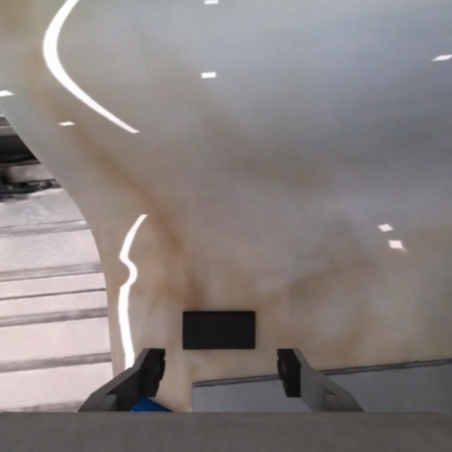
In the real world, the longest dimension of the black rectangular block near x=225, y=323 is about 0.063 m.
